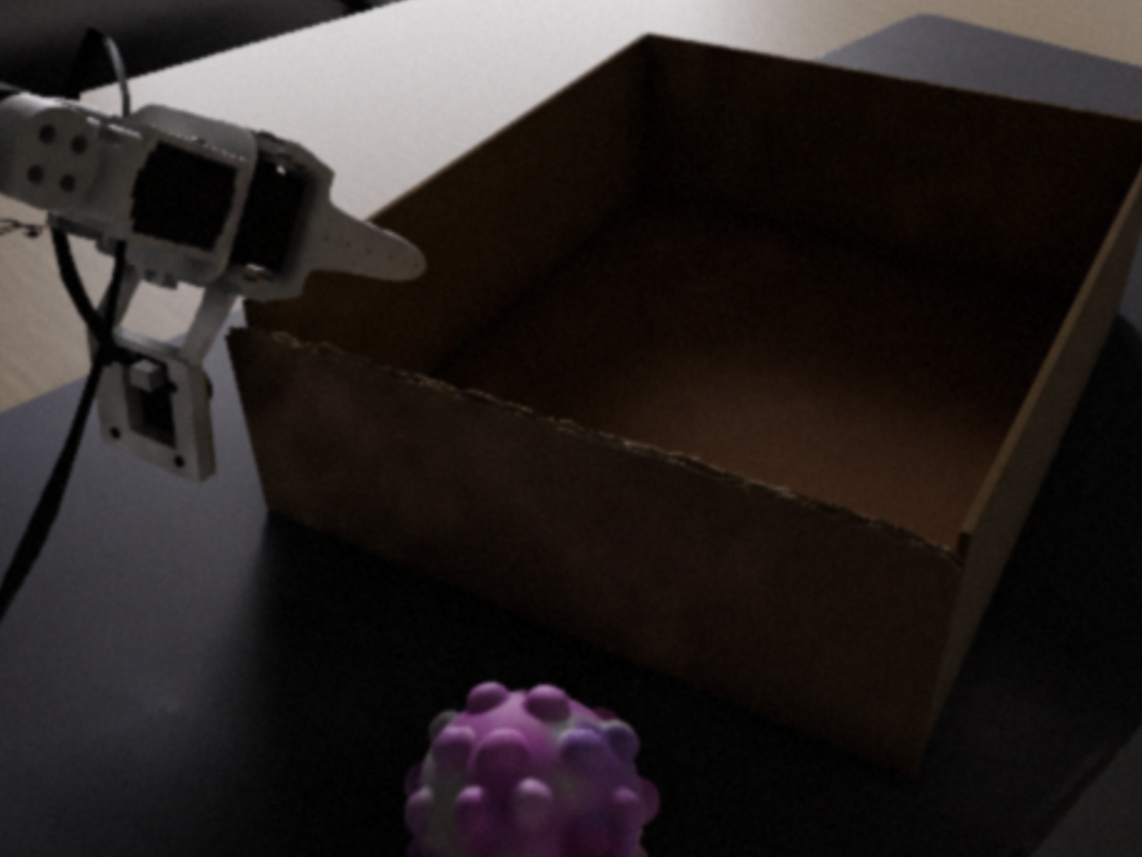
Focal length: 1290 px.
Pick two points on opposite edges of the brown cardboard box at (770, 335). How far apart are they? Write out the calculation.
Physical span: about 25.2 cm
Edges: (414, 187), (1054, 454)
Span in the image = sqrt((1054 - 414)^2 + (454 - 187)^2) = 693 px
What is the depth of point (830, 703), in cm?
37.2
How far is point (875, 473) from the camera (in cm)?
48.0
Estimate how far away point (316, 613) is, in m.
0.432
